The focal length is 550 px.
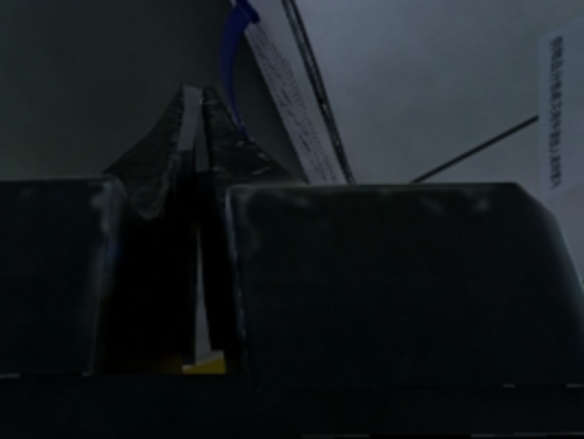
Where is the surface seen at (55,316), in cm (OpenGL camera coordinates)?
(-1.3, -0.5, -3.1)

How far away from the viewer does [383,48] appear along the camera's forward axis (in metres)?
0.148

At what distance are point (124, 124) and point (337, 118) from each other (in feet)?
0.416

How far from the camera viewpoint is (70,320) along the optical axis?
31 mm

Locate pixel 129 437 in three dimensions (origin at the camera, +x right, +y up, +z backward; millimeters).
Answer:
(-9, -11, -30)

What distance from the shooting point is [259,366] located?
0.032 metres

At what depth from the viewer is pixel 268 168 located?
0.293 feet

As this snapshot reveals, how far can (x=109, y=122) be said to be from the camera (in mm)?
242

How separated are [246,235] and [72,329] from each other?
11mm

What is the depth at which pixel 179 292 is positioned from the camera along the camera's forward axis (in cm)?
8.6

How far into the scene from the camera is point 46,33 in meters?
0.199

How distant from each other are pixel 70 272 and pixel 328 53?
122 mm

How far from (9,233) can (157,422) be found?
14 mm

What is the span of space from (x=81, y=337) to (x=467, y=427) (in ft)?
0.067

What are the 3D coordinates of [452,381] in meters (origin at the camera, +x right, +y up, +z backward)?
(0.008, -0.008, -0.033)

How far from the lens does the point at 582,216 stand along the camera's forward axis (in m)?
0.236

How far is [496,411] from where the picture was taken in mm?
33
